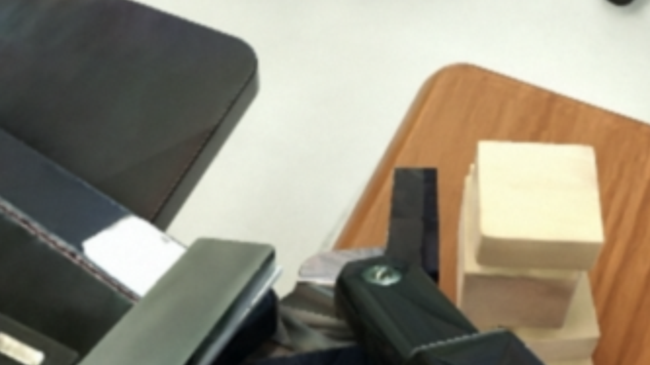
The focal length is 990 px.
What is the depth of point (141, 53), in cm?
44.0
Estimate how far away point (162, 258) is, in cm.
37.1
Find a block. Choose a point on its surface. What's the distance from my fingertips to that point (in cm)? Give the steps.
Where the fingertips would meet: at (602, 217), depth ~ 17.2 cm
Block: at (514, 194), depth ~ 24.3 cm
Ahead = object depth - fingertip depth = 24.3 - 17.2 = 7.1 cm
Right of the fingertips ~ -0.7 cm
Down from the fingertips ~ -0.4 cm
Total distance = sqrt(ahead**2 + right**2 + down**2) = sqrt(7.1**2 + (-0.7)**2 + (-0.4)**2) = 7.1 cm
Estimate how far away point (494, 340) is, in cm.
10.2
